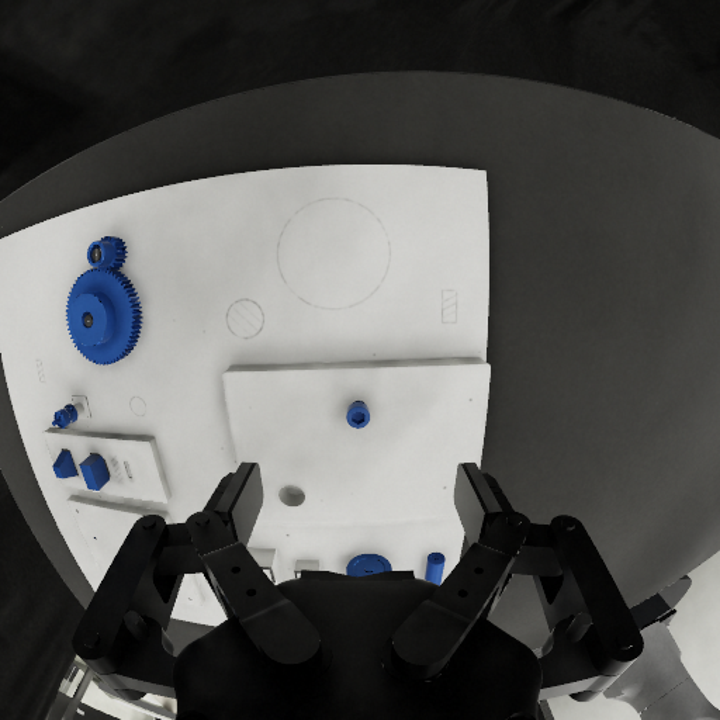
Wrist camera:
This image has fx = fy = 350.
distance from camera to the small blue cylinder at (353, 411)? It's roughly 178 mm from the lens.
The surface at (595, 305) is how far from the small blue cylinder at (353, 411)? 179 mm
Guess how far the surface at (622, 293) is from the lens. The depth is 201 mm.
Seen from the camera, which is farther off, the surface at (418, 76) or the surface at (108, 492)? I'd go with the surface at (108, 492).
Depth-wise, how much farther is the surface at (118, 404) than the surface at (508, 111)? The surface at (118, 404) is 32 mm farther back.
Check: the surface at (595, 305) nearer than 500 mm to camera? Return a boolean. True
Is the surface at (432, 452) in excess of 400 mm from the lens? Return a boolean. False
